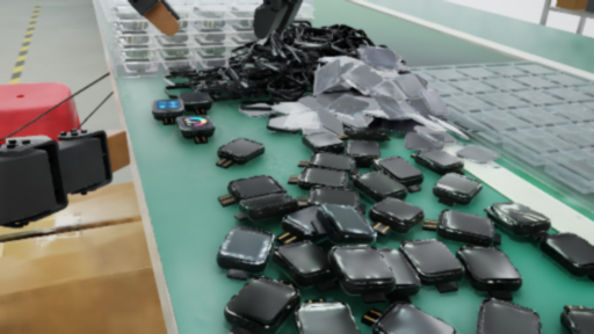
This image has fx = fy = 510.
Q: Find the distance between pixel x=591, y=316 and the camera.
A: 300 millimeters
Q: From this vantage point, how far off is pixel x=255, y=178?
A: 443 millimeters
Q: camera distance: pixel x=254, y=181 less than pixel x=159, y=326? Write 1 for yes and 0 for no.
A: 1
Q: Is pixel x=116, y=218 farther from the camera than pixel x=564, y=276, or is it the other way around?
A: pixel x=116, y=218
Q: Where along the depth axis is pixel x=355, y=130, counting from the camera?
A: 533 millimeters
